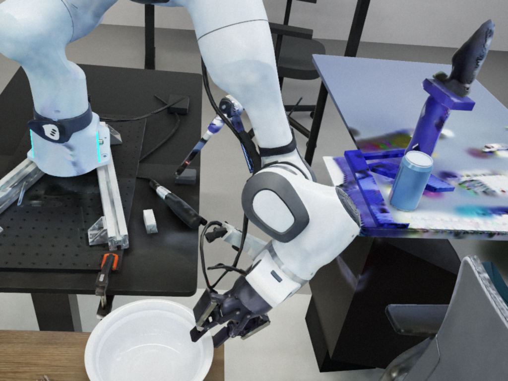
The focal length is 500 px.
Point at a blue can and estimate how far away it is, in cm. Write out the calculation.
Location: (414, 168)
Edges: (398, 208), (422, 152)
Apparent size = √((422 - 398)² + (208 - 152)²) = 61 px
Real size ≈ 14.6 cm
Depth = focal length × real size / apparent size = 500 × 14.6 / 61 = 119.7 cm
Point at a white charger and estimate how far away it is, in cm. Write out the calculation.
Location: (148, 216)
Edges: (147, 209), (152, 233)
Apparent size = √((152 - 147)² + (233 - 209)²) = 25 px
Real size ≈ 5.7 cm
Depth = focal length × real size / apparent size = 500 × 5.7 / 25 = 114.0 cm
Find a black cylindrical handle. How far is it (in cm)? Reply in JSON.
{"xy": [189, 213], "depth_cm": 111.3}
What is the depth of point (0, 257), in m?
0.980
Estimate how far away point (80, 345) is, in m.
0.900
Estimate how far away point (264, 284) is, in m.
0.722
